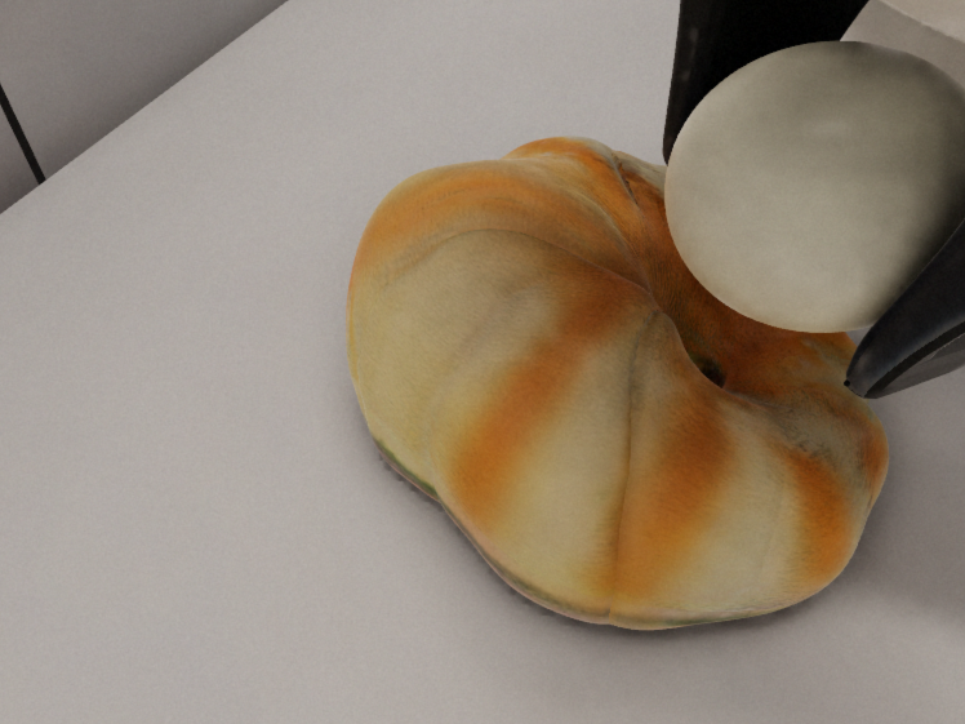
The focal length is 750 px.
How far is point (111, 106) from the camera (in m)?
0.24
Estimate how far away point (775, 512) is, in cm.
11.2
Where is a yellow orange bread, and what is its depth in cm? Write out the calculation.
Position in the image: (534, 254)
Edge pixels: (390, 191), (819, 591)
Apparent size = sqrt((819 - 390)**2 + (591 - 191)**2) = 587 px
True size ~ 9.7 cm
Depth = focal length * true size / apparent size = 750 * 9.7 / 587 = 12.4 cm
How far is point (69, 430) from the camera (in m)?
0.15
